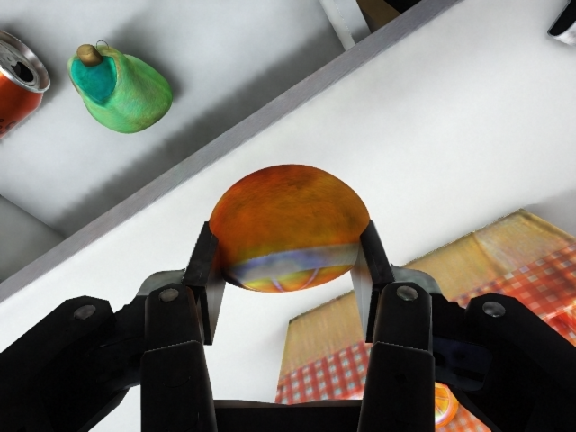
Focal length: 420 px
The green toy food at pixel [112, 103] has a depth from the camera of 32.2 cm.
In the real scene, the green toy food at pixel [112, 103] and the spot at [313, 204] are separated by 25.8 cm, point to point.
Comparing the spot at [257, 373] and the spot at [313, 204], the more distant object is the spot at [257, 373].
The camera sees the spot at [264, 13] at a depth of 36.5 cm.
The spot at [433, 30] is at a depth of 23.6 cm.
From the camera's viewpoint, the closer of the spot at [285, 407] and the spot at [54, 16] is the spot at [285, 407].
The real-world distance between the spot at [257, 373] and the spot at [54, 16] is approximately 37.2 cm.
